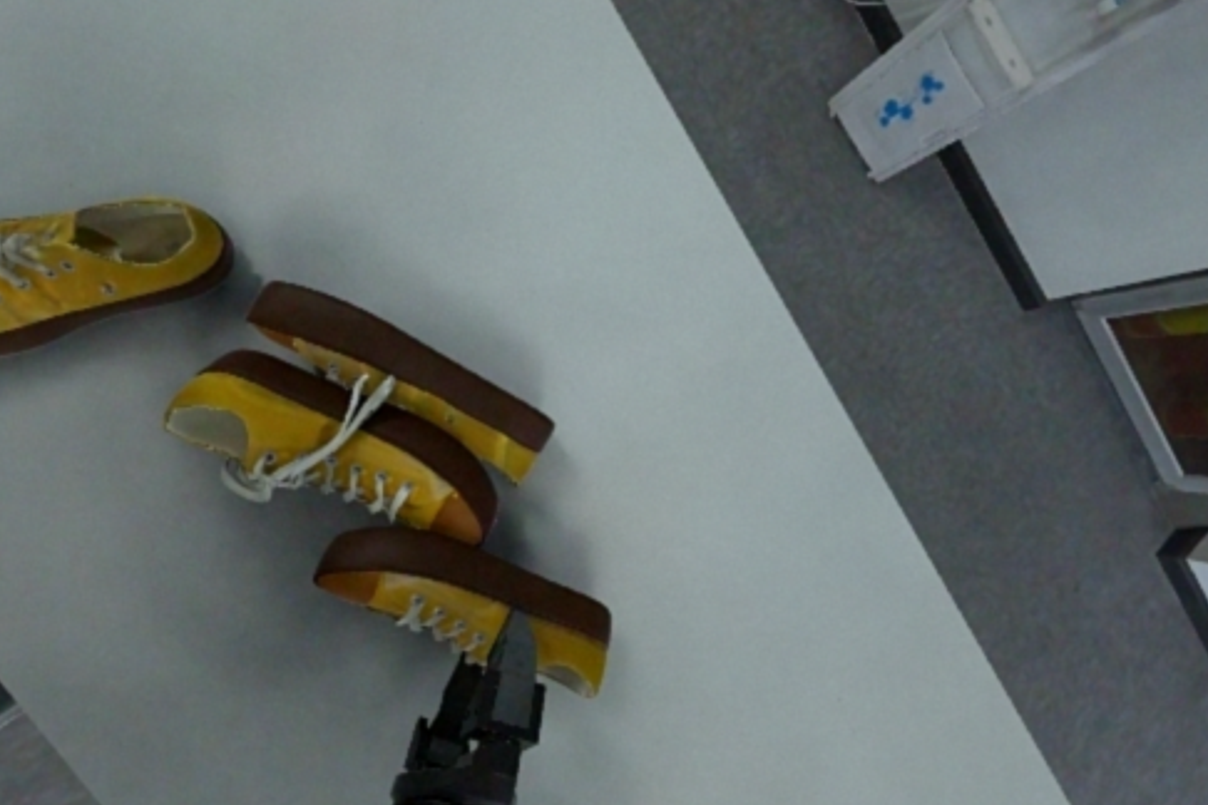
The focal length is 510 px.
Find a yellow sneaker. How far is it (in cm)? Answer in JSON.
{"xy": [468, 617], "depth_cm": 36.4}
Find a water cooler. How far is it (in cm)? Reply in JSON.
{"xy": [1077, 3], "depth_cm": 101.4}
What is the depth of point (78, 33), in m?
0.385
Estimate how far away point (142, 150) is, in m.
0.392
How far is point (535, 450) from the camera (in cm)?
40.7
